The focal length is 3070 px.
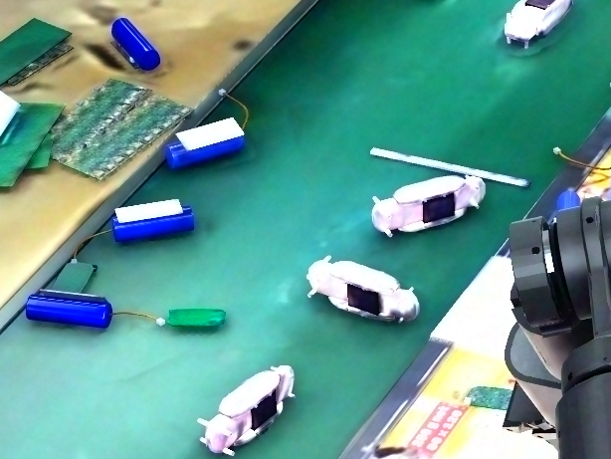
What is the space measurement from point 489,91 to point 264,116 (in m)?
0.191

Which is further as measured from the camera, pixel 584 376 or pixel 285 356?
pixel 285 356

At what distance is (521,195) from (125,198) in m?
0.319

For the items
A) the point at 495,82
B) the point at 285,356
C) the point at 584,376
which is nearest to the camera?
the point at 584,376

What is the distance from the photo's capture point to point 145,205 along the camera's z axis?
243.9 cm

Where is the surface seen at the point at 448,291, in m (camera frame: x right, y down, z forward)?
(0.110, 0.047, 2.358)

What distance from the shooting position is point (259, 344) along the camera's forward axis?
2.314 m

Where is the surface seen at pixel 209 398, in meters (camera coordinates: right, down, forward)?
(-0.071, 0.125, 2.263)

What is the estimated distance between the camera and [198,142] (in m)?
2.509

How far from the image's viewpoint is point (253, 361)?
7.535ft

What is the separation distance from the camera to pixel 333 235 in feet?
7.965

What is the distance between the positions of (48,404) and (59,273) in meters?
0.167

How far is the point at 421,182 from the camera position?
2424 mm

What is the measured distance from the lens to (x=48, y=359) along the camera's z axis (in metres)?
2.313

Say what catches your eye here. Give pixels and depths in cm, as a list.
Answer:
- toy (411, 210): 241.3 cm

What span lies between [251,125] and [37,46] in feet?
0.744

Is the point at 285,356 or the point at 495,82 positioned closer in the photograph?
the point at 285,356

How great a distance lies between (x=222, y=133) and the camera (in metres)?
2.518
